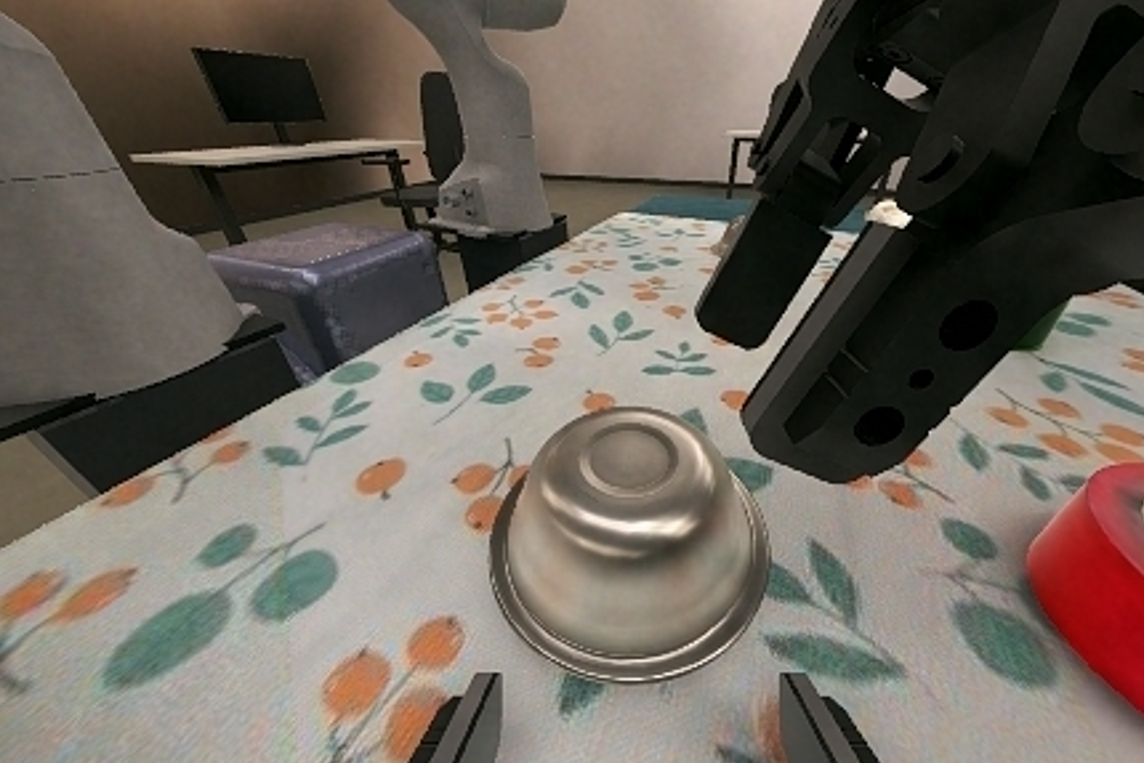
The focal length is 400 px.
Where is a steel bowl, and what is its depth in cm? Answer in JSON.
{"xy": [634, 495], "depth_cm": 15.9}
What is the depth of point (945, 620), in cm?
16.1
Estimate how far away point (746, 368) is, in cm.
31.8
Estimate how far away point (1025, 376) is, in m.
0.31
